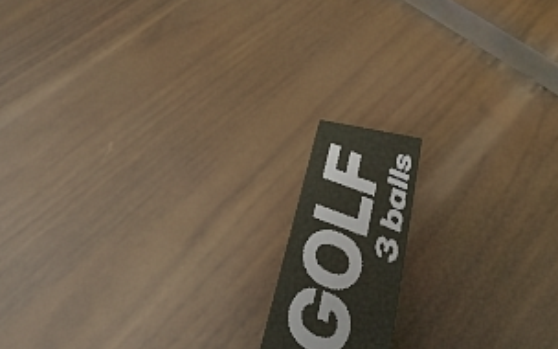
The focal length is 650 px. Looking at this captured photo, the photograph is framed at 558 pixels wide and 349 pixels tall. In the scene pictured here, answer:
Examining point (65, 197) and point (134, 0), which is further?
point (134, 0)

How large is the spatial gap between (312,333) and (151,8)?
0.207 meters

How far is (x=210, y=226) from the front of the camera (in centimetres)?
28.5

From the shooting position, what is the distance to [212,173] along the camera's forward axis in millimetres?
298

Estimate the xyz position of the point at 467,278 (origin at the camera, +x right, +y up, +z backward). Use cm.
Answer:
(7.8, -4.3, -26.8)

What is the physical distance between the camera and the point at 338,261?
0.229 meters

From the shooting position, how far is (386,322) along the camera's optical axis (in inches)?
8.57

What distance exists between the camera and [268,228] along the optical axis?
0.930ft

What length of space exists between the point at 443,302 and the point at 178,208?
11.9 cm

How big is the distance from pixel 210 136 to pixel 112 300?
0.270ft

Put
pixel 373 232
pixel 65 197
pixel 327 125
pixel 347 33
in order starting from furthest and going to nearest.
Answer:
pixel 347 33
pixel 65 197
pixel 327 125
pixel 373 232

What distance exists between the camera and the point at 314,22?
0.338 metres

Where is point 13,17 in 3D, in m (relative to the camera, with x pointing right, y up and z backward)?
(-0.138, 0.083, -0.348)

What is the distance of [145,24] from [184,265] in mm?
136

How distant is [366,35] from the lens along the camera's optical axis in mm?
333

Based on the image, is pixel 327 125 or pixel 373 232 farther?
pixel 327 125

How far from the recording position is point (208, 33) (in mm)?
337

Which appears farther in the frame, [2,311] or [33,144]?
[33,144]

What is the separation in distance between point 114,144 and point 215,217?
62 mm

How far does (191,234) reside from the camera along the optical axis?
284 mm

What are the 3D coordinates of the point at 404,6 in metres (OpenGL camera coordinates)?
(0.069, 0.092, -0.342)

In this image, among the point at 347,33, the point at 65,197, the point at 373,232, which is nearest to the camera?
the point at 373,232

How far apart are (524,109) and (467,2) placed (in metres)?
0.074
